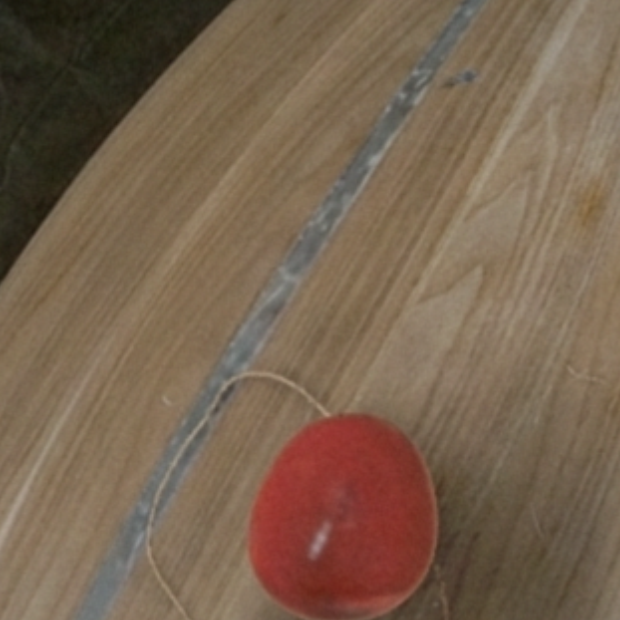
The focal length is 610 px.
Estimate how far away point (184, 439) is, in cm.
32.1
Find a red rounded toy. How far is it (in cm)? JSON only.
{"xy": [339, 547], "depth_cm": 20.3}
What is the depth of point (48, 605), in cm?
30.3
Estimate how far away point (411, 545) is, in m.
0.22
